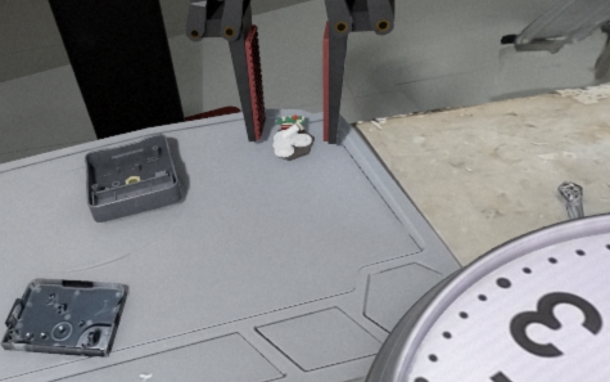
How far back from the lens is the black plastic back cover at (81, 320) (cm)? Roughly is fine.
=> 25 centimetres
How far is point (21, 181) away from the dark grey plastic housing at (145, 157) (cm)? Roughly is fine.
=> 9 centimetres
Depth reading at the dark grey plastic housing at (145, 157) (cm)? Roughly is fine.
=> 34 centimetres
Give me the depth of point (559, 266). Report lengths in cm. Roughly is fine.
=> 25 centimetres
